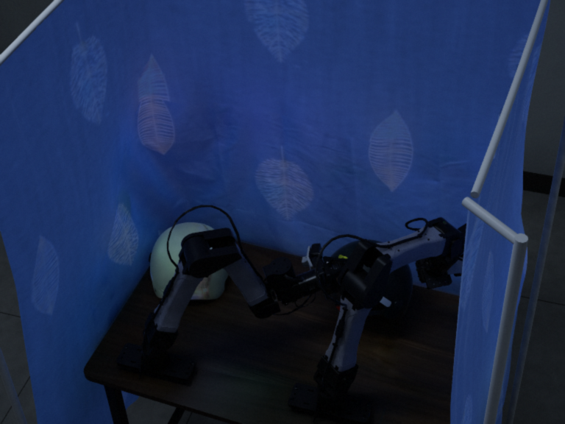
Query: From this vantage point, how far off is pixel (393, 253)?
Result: ~225 centimetres.
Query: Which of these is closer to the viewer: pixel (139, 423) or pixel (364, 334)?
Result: Pixel (364, 334).
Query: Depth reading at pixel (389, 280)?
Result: ~256 centimetres.
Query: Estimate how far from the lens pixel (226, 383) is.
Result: ~258 centimetres.
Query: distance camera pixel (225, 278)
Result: ~279 centimetres.
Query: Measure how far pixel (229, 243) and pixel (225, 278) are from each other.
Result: ~38 centimetres.
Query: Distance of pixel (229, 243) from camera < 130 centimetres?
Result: No.
